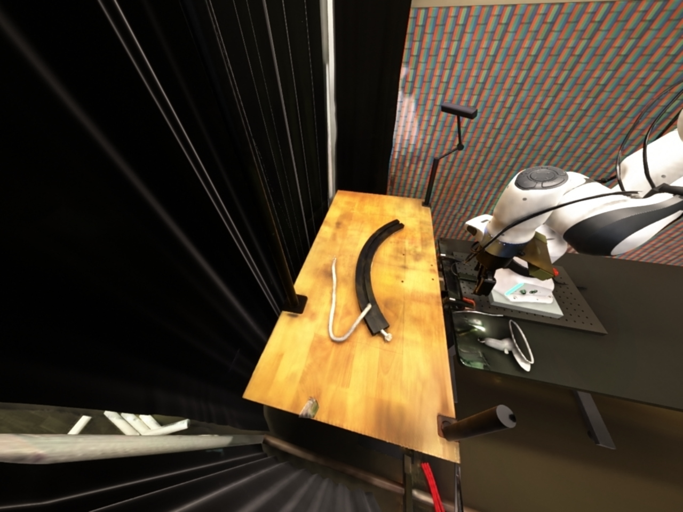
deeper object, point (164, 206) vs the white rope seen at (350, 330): white rope seen at (350, 330)
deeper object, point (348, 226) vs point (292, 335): point (348, 226)
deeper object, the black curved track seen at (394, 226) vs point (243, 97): black curved track seen at (394, 226)
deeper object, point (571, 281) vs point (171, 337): point (571, 281)
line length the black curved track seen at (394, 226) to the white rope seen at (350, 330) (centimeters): 60.5
